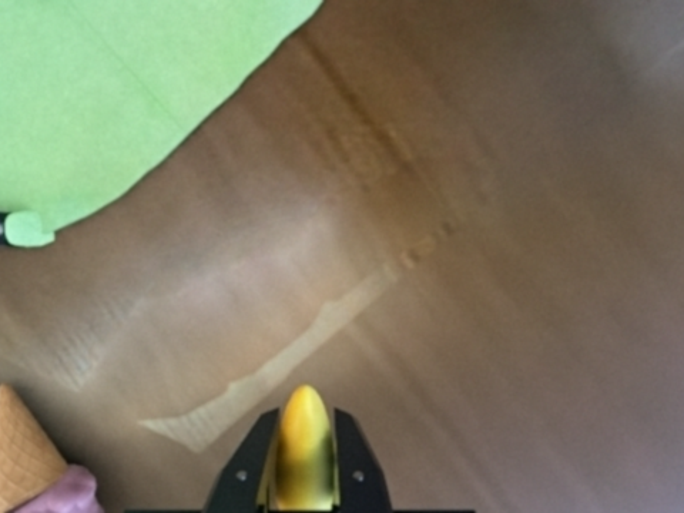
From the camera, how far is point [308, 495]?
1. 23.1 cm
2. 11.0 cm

2.

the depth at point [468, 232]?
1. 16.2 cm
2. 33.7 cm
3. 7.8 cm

1.

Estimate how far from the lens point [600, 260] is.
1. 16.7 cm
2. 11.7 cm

1.

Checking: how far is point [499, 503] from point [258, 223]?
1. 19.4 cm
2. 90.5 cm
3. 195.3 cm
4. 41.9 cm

1.

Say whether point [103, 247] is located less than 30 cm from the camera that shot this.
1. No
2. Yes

2.

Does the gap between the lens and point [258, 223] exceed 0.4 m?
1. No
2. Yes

1.

